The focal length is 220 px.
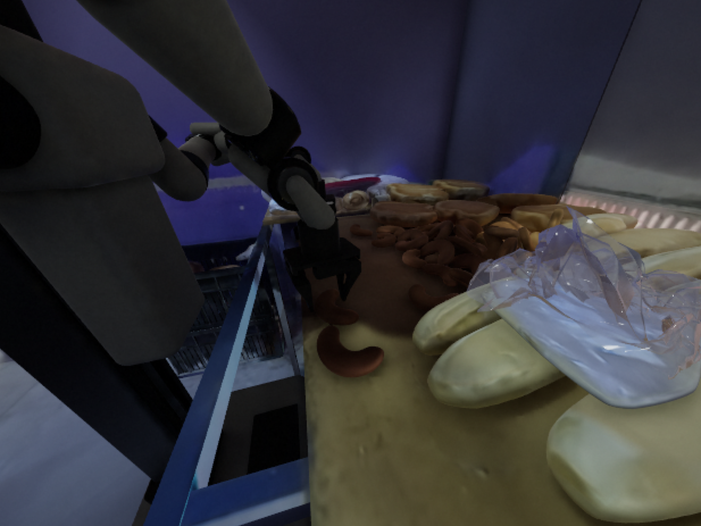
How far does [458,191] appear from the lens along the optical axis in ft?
2.97

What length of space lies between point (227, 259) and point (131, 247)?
1021 mm

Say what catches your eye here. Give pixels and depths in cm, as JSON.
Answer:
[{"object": "clear plastic bag", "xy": [591, 255], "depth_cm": 19.9}]

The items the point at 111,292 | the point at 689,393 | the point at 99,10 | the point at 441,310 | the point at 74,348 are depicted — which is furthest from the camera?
the point at 74,348

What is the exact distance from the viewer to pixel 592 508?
0.14m

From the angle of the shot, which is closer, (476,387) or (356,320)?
(476,387)

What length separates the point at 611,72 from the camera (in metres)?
0.58

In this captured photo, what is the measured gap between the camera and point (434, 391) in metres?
0.21

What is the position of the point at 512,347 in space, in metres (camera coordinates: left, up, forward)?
(-0.165, -0.086, 0.221)

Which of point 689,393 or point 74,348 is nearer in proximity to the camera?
point 689,393

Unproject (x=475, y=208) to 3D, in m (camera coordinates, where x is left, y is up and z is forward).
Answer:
(-0.396, 0.170, 0.696)

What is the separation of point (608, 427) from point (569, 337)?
0.07 m

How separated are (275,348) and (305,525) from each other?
72.6cm

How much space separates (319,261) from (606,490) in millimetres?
294

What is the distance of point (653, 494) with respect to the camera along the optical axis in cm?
12.8

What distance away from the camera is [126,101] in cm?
30.5

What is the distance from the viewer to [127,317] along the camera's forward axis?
1.058ft

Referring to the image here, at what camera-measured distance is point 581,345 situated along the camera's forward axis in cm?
19.1
